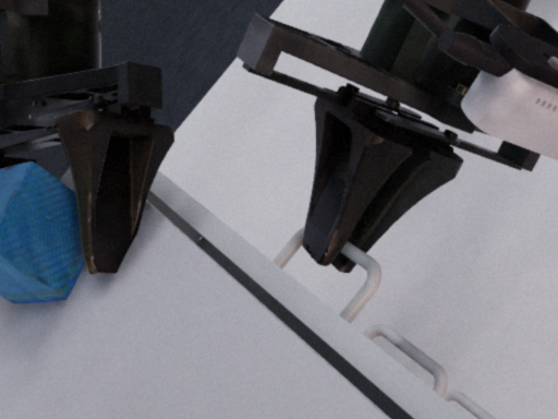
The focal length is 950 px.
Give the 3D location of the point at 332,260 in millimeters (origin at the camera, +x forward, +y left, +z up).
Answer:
(436, -25, -23)

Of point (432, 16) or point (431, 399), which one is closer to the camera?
point (431, 399)

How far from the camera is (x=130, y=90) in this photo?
0.429m

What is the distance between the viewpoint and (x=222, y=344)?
0.363 m

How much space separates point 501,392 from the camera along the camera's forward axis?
69.4 cm

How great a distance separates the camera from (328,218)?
434 millimetres

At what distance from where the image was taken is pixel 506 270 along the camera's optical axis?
75.9cm

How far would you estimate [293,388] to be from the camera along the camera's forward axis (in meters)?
0.324

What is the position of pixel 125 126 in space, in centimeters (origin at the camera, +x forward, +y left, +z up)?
(43.4, 7.0, 3.8)

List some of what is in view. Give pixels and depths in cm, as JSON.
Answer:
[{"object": "blue block", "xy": [39, 251], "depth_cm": 45.2}]

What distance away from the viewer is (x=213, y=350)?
1.196 ft

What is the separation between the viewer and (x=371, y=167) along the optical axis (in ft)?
1.339

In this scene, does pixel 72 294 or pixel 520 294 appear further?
pixel 520 294

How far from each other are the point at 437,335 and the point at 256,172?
14.78 inches

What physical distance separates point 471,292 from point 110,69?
1.400 feet

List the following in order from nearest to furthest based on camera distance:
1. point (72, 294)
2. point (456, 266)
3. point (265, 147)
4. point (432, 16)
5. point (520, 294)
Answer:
point (432, 16)
point (72, 294)
point (520, 294)
point (456, 266)
point (265, 147)

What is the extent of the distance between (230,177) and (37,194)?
0.656 meters

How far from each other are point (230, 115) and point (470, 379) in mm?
572
